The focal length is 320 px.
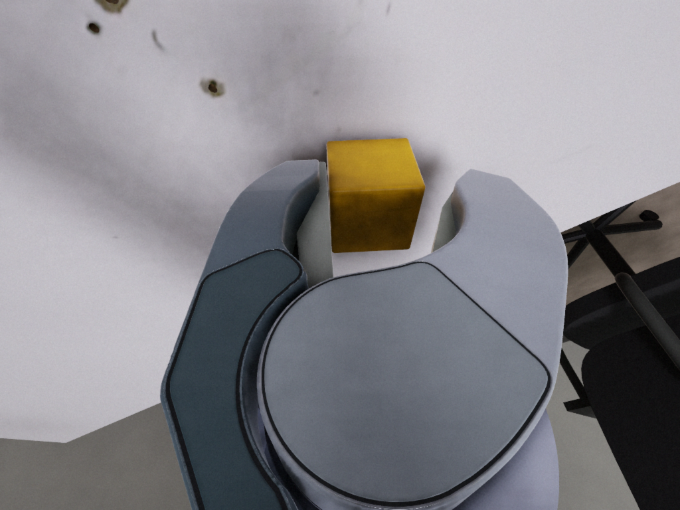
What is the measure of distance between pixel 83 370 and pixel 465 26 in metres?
0.470

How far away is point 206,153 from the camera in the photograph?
0.158 meters

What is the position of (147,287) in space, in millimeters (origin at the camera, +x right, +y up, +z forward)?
(-148, -25, 243)

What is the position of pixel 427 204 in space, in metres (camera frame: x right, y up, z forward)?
(0.054, 0.031, 0.194)

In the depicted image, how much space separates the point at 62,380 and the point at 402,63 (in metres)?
0.494

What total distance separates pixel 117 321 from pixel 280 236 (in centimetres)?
27.9

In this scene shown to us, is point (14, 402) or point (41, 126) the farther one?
point (14, 402)

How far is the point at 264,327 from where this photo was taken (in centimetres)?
6.1

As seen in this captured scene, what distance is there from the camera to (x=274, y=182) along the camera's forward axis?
106 millimetres

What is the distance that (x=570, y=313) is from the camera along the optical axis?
0.994 meters

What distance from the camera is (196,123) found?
0.146m

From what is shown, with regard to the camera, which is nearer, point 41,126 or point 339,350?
point 339,350

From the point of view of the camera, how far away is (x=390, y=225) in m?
0.149

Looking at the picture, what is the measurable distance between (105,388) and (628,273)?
1.440 m

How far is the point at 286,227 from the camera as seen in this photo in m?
0.089

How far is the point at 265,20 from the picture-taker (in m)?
0.117

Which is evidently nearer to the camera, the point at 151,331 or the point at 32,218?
the point at 32,218
